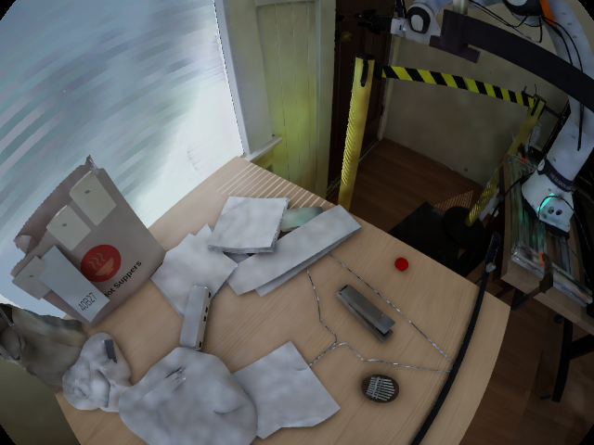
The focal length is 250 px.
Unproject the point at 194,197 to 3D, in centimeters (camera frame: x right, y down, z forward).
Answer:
(-29.2, -7.0, 66.1)

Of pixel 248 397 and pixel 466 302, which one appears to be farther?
pixel 466 302

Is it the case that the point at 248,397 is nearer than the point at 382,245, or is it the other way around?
the point at 248,397

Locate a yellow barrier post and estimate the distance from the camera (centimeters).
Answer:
(356,119), 79.7 centimeters

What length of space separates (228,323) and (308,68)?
0.918 metres

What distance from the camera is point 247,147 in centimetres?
79.9

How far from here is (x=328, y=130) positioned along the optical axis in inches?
46.95

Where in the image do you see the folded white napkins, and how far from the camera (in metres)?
[236,231], 0.565 metres

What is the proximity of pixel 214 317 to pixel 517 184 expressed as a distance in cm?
92.3

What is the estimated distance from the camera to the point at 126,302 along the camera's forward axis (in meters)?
0.471

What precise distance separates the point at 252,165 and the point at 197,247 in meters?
0.313

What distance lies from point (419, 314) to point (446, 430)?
0.256 meters

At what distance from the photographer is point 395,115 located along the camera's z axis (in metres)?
1.820

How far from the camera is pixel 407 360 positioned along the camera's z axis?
15.20 inches

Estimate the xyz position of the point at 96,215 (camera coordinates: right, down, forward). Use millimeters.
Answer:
(-356, -12, 340)

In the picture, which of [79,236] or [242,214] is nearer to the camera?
[79,236]

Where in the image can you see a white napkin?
(191, 251)

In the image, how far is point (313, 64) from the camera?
33.50 inches

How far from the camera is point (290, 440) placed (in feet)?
1.017

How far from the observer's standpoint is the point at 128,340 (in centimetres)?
41.6
